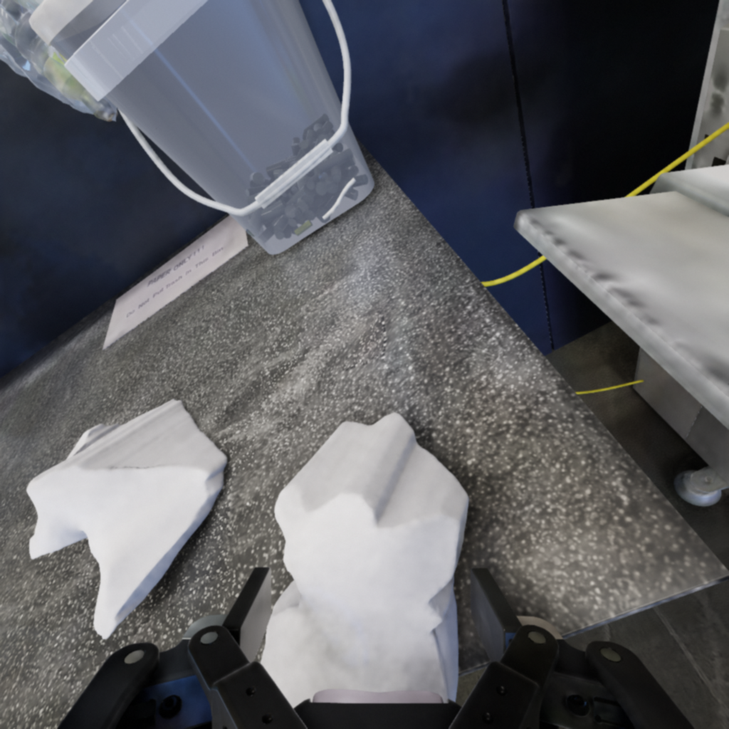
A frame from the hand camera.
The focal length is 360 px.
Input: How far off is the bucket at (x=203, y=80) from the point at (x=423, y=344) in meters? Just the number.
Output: 0.276
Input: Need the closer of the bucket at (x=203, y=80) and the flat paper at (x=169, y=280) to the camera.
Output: bucket
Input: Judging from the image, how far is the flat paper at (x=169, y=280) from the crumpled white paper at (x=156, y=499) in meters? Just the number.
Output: 0.395
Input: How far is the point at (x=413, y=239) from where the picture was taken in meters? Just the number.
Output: 0.332
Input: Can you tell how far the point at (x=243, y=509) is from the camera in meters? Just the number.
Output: 0.261
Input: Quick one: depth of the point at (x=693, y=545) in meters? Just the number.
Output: 0.146
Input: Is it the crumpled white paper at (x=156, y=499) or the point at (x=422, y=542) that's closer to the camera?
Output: point at (x=422, y=542)
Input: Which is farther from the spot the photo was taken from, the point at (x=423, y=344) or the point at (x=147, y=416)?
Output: point at (x=147, y=416)
